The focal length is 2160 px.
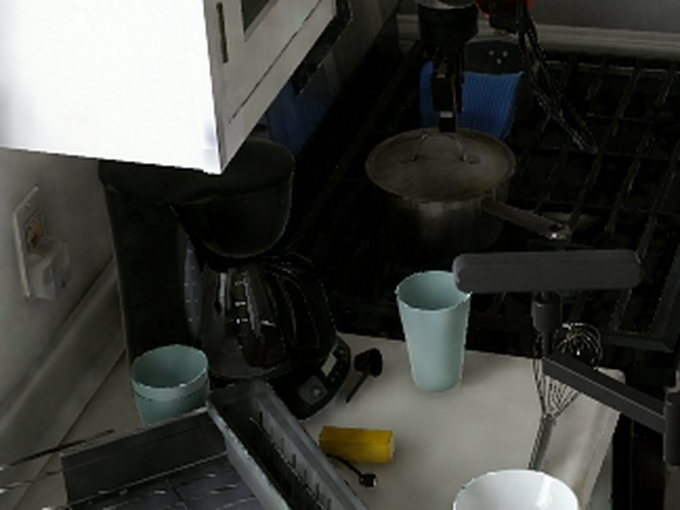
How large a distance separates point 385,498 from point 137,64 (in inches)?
24.36

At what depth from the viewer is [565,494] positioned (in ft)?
7.743

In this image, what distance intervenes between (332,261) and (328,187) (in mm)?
107

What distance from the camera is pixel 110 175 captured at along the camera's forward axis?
245.8 centimetres

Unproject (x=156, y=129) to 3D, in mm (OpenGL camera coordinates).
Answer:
(-182, 124, -2129)

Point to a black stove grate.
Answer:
(666, 326)

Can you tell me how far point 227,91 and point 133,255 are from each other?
0.422m

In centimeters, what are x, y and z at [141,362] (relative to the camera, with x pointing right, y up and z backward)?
(-22.5, -12.1, -244.5)

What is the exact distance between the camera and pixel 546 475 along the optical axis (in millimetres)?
2380

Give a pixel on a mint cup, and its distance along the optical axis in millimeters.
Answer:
(183, 366), 2465 millimeters

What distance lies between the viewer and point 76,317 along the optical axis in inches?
103.64

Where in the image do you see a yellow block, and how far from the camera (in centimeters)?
[359, 448], 247.8 centimeters

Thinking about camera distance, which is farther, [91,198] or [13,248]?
[91,198]

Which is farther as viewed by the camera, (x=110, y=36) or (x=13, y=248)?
(x=13, y=248)

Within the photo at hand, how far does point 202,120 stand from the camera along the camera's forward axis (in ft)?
6.911

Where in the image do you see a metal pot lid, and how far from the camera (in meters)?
(456, 171), 2.767 meters

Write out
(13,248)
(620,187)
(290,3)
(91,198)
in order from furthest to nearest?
(620,187)
(91,198)
(13,248)
(290,3)

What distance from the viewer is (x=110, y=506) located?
93.15 inches

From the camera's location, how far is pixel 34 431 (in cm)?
253.1

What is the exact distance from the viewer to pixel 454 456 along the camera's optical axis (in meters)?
2.487

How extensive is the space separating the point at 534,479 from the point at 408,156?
1.892 feet
